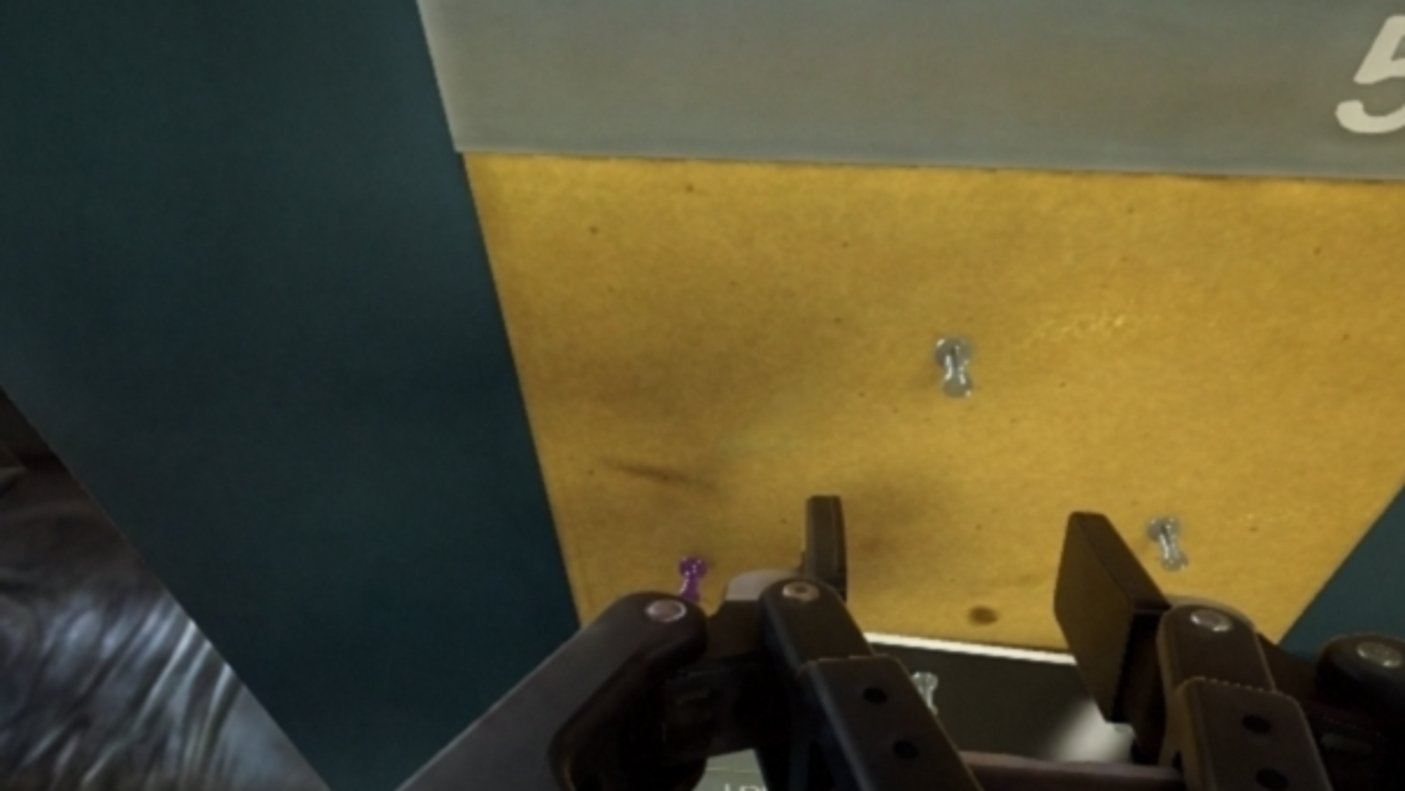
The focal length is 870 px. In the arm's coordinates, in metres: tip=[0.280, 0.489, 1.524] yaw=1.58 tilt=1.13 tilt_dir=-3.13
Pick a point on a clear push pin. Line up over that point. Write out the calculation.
Clear push pin: at (957, 350)
Spot straight below the gripper: below the image
Error right in the image ~ 0.005 m
Error up in the image ~ 0.053 m
Image right, in the arm's axes = (cos(yaw), sin(yaw)) = (cos(1.58), sin(1.58)) = (-0.009, 1.000)
Image up, in the arm's axes = (-sin(yaw), cos(yaw)) = (-1.000, -0.009)
Move = error right * image right + error up * image up = 0.005 * (-0.009, 1.000) + 0.053 * (-1.000, -0.009) = (-0.053, 0.005) m
Goal = tip + move = (0.280, 0.489) + (-0.053, 0.005) = (0.227, 0.494) m
Distance to move = sqrt((-0.053)**2 + 0.005**2) = 0.053 m
Lined up to begin with (within 0.02 m)? 0.053 >= 0.02, so no
